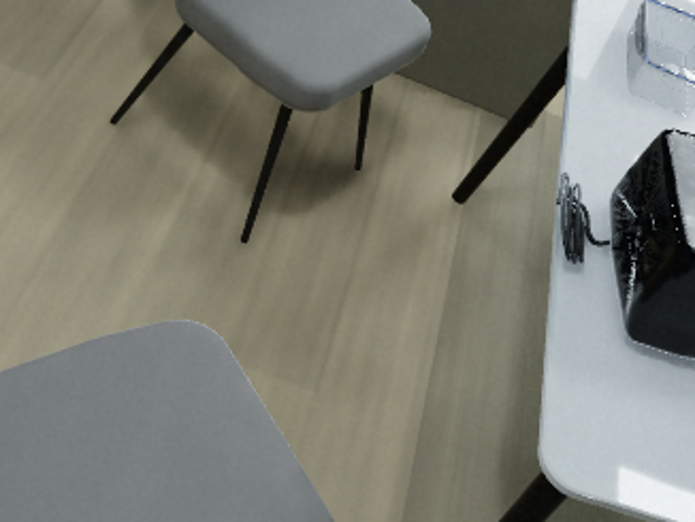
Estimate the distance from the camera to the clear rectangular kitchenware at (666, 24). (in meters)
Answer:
1.8 metres
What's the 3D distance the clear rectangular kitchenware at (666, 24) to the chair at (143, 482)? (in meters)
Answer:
1.1 metres
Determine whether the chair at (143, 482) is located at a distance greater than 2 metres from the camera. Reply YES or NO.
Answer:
NO
